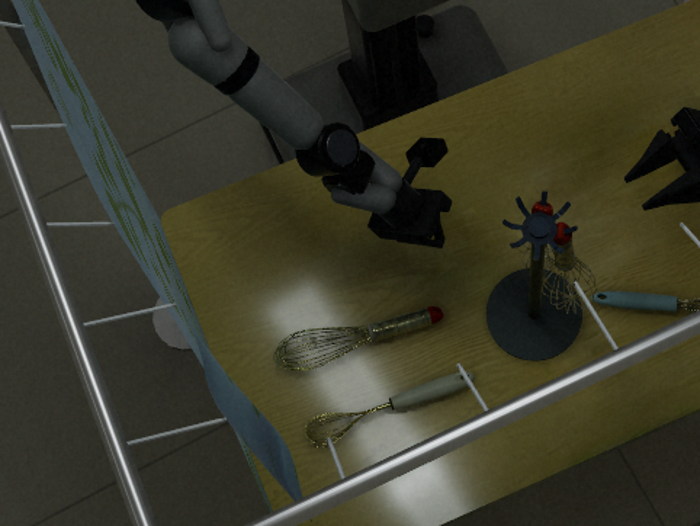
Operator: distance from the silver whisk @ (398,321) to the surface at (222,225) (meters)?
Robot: 0.31 m
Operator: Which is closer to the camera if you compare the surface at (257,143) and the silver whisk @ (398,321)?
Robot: The silver whisk @ (398,321)
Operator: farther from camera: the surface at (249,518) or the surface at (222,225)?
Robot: The surface at (249,518)
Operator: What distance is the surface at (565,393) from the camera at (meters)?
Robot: 1.27 m
